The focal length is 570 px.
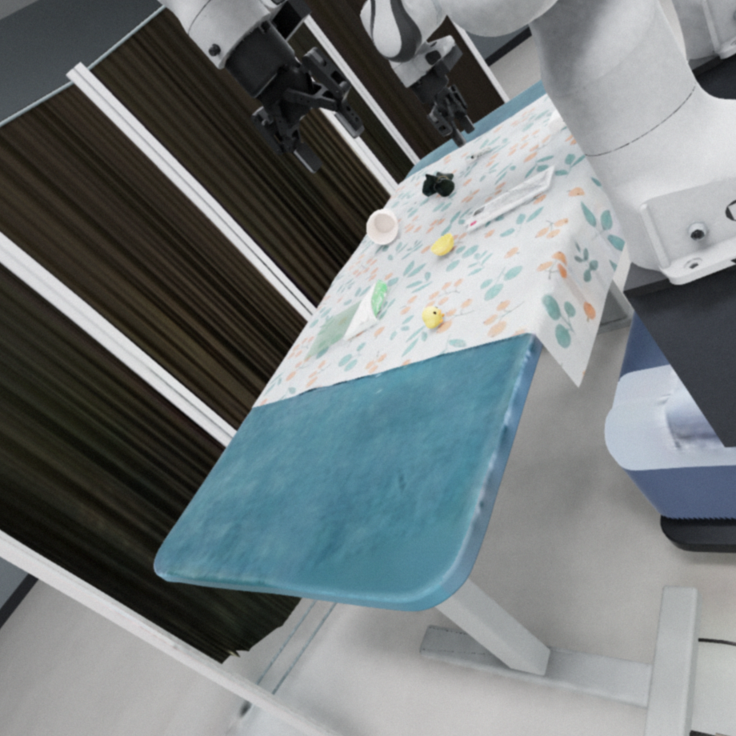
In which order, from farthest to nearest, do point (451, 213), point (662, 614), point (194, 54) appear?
point (194, 54) → point (451, 213) → point (662, 614)

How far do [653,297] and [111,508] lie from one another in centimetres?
122.8

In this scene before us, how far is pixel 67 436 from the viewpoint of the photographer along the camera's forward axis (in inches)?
50.77

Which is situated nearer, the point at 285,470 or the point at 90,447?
the point at 285,470

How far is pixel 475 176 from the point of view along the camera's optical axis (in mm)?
1259

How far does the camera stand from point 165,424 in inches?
54.61

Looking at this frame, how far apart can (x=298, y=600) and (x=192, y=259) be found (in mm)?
973

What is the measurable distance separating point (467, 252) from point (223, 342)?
0.796 m

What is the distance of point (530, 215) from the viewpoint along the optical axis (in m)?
0.917

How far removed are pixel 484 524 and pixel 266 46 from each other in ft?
1.887

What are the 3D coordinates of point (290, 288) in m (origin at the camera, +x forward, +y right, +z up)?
(1.752, -0.235, 0.243)

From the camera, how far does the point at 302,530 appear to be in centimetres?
73.4

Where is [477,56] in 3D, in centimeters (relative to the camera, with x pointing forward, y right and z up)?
(237.5, 45.4, 129.3)

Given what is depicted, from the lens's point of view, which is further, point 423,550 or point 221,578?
point 221,578

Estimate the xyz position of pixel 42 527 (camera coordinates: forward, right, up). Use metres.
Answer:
(1.274, -0.721, -0.353)

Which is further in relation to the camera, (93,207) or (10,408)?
(93,207)

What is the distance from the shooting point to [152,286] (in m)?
1.442

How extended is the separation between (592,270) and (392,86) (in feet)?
5.671

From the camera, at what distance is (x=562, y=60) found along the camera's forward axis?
1.673ft

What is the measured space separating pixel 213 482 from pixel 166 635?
10.31 inches

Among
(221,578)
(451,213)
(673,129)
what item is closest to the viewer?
(673,129)

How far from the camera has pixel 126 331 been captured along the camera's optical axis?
1359 mm

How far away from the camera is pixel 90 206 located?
138.6 centimetres
